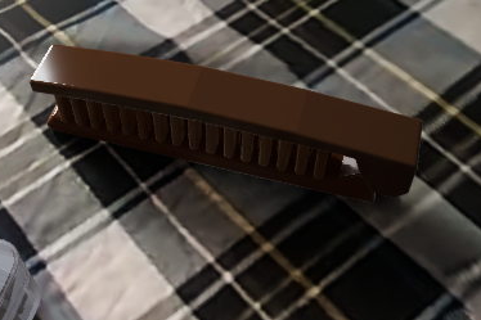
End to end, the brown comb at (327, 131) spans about 0.093 metres.
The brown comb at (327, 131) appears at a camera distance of 0.132 metres.
